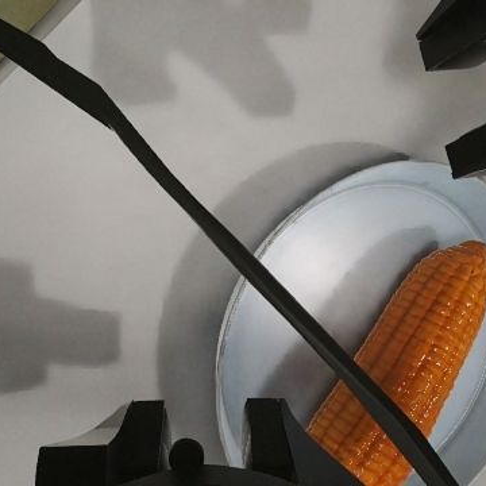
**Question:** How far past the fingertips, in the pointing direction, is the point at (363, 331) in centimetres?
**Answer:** I'd say 8.1 centimetres.

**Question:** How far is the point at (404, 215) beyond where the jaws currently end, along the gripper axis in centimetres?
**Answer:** I'd say 8.8 centimetres.

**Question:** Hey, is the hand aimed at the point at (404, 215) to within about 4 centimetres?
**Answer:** no

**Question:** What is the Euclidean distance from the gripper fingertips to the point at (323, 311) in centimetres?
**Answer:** It measures 9.1 centimetres.

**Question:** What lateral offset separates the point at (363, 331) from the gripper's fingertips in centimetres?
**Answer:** My estimate is 7.4 centimetres right.

